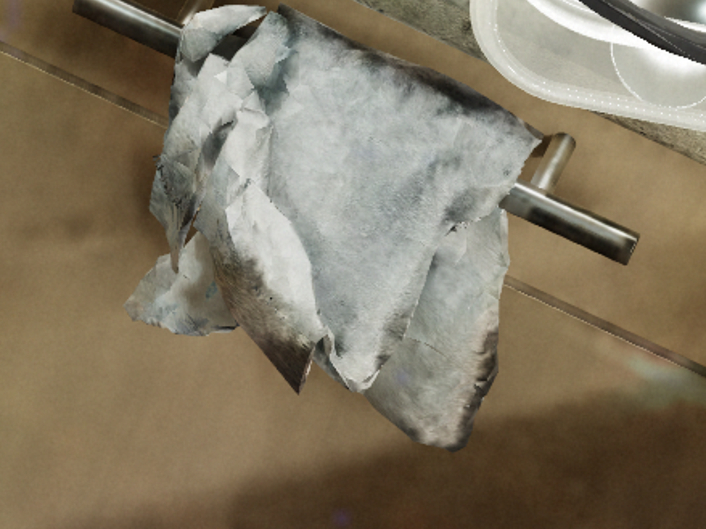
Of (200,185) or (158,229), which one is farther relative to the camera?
(158,229)

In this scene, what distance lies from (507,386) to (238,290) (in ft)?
0.536

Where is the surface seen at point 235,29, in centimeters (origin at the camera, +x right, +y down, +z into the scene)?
(-3.9, -7.8, 219.1)

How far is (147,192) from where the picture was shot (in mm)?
2328

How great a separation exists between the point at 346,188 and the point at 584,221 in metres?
0.080

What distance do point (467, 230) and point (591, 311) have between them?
6.9cm

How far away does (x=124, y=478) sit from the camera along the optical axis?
8.018 ft

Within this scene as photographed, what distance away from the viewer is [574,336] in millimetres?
2301

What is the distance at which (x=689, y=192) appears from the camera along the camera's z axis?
7.317ft

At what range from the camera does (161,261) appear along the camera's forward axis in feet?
7.505

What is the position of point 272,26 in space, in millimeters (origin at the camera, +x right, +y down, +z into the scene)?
(-27, -79, 2192)

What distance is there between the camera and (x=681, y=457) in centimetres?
232.5

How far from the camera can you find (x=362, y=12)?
2.226 m

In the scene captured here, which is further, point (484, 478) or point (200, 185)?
point (484, 478)

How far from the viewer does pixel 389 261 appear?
87.46 inches

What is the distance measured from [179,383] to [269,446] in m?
0.040
